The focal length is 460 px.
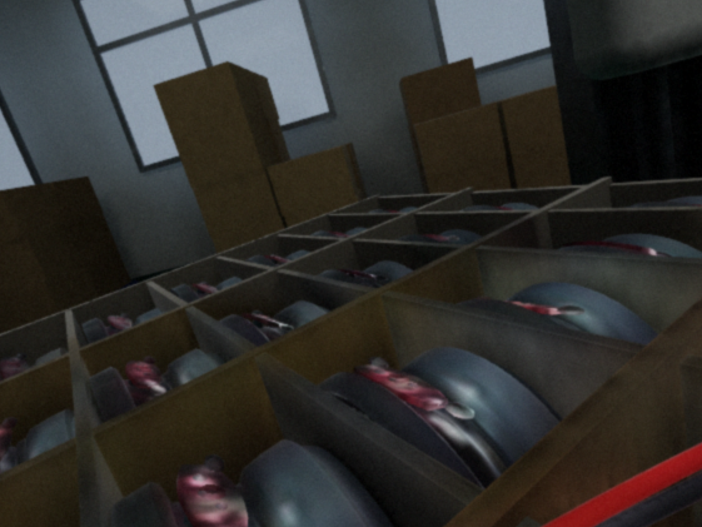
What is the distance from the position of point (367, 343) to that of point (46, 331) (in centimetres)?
14.8

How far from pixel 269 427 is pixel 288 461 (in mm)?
30

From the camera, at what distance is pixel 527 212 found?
0.139 m

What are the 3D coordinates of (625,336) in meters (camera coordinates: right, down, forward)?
(0.049, 0.013, 0.081)

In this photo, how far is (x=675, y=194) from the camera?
13.4cm

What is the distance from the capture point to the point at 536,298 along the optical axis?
3.67 inches

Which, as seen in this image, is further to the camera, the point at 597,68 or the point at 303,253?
the point at 597,68

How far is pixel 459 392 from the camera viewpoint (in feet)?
0.235

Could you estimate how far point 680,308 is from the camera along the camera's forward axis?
81 mm

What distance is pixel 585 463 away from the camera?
44 millimetres

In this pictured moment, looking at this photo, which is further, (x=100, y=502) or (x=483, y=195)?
(x=483, y=195)

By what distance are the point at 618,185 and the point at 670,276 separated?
77mm

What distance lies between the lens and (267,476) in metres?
0.064

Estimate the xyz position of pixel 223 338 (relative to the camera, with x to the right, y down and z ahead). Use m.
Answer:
(-0.030, 0.018, 0.109)

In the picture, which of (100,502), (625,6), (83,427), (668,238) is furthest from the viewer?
(625,6)

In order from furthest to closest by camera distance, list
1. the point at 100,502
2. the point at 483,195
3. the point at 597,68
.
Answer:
1. the point at 597,68
2. the point at 483,195
3. the point at 100,502

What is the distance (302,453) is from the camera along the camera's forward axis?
2.58 inches

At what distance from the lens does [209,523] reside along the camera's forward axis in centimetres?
5.3

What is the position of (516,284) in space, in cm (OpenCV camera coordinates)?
(4.0, 0.5, 11.2)

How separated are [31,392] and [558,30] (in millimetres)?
528

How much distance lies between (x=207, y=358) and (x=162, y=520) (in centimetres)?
6.1

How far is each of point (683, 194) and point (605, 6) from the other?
9.49 inches

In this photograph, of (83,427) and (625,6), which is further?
(625,6)
